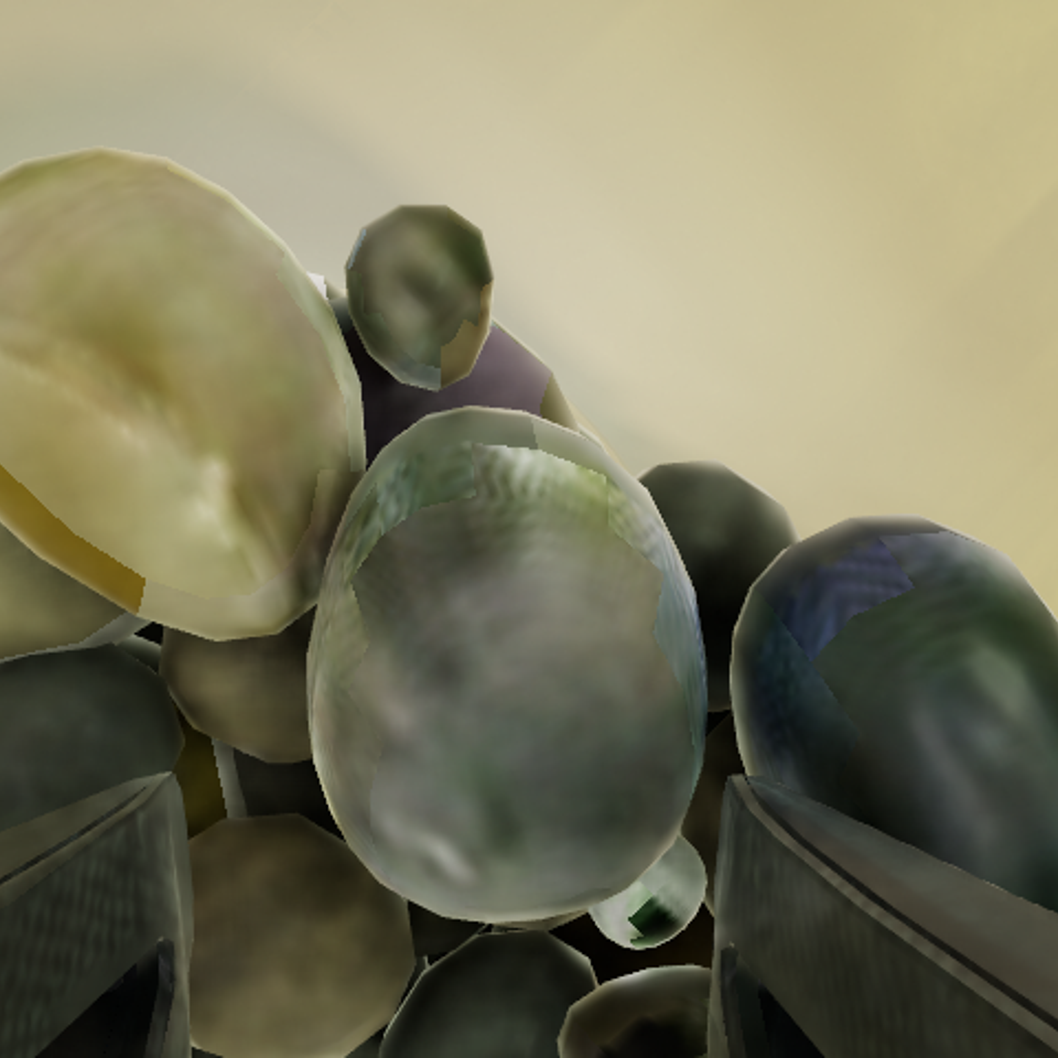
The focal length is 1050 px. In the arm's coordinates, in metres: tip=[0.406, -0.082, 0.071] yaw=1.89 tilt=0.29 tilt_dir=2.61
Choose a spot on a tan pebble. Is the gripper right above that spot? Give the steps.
Tan pebble: pixel (175, 497)
Where the gripper would land: (434, 839)
Offset right in the picture ≈ -0.018 m
Offset up in the picture ≈ 0.026 m
Picture right, in the arm's axes = (cos(yaw), sin(yaw)) = (cos(1.89), sin(1.89)) = (-0.314, 0.949)
Picture up, in the arm's axes = (-sin(yaw), cos(yaw)) = (-0.949, -0.314)
Move = offset right × picture right + offset up × picture up = -0.018 × (-0.314, 0.949) + 0.026 × (-0.949, -0.314) = (-0.019, -0.025) m
Goal = tip + move = (0.406, -0.082) + (-0.019, -0.025) = (0.387, -0.107) m
Length of the move = √((-0.019)² + (-0.025)²) = 0.031 m
Lined up (within 0.02 m)? 0.031 ≥ 0.02, so no
